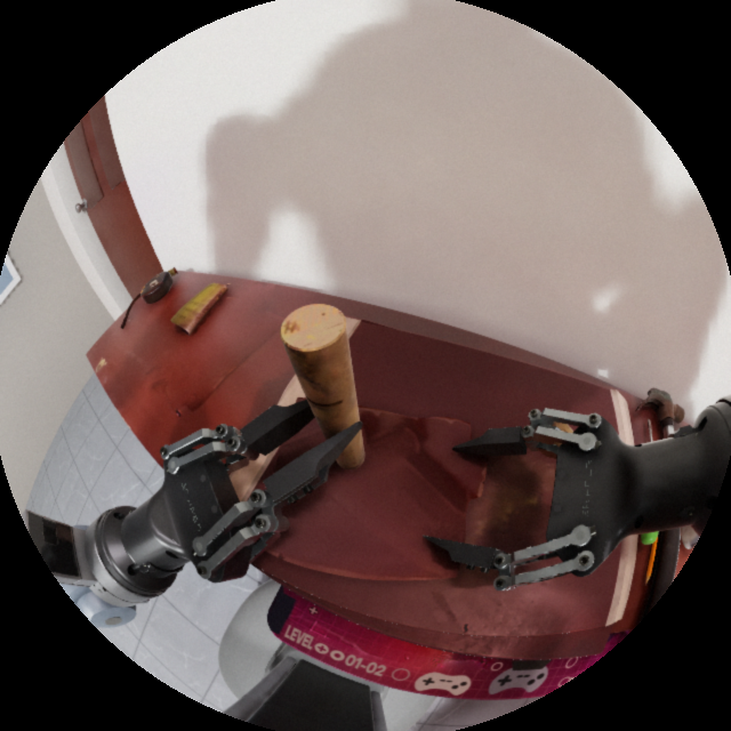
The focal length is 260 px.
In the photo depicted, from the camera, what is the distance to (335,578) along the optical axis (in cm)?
13.9

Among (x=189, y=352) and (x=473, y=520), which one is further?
(x=189, y=352)

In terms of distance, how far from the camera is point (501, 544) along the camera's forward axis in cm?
14.4

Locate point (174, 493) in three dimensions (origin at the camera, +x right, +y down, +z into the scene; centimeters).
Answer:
(-11.6, 7.8, 11.3)

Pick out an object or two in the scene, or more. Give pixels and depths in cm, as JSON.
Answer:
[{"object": "light wooden dowel", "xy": [311, 356], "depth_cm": 8.2}, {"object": "curled yellow sandpaper", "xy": [192, 320], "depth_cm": 30.7}]

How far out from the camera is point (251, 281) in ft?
1.244

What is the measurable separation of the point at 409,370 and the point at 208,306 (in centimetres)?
30.1

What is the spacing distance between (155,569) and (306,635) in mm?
123

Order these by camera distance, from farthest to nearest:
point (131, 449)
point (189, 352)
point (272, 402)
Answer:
point (131, 449)
point (189, 352)
point (272, 402)

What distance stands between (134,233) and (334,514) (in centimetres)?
112.2

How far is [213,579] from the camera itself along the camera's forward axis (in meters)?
0.085

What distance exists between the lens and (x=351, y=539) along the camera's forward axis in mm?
156

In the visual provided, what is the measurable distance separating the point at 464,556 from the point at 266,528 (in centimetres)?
11.2

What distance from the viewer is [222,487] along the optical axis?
0.405ft

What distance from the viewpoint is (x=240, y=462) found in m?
0.141

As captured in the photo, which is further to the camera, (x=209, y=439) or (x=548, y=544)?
(x=209, y=439)

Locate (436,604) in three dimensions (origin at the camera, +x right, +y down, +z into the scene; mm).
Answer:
(50, 167, 122)

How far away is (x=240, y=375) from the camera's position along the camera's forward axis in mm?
262
